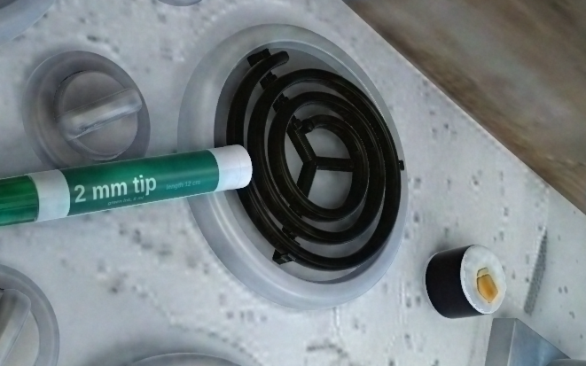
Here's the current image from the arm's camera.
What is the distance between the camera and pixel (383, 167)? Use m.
Around 0.434 m.
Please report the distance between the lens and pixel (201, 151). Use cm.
Around 35.5 cm.
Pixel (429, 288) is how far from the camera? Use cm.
Around 45.7 cm.
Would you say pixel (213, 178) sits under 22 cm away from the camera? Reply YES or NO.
NO.
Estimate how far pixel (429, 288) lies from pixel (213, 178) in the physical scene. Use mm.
Around 153 mm.
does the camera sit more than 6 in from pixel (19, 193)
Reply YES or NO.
YES.
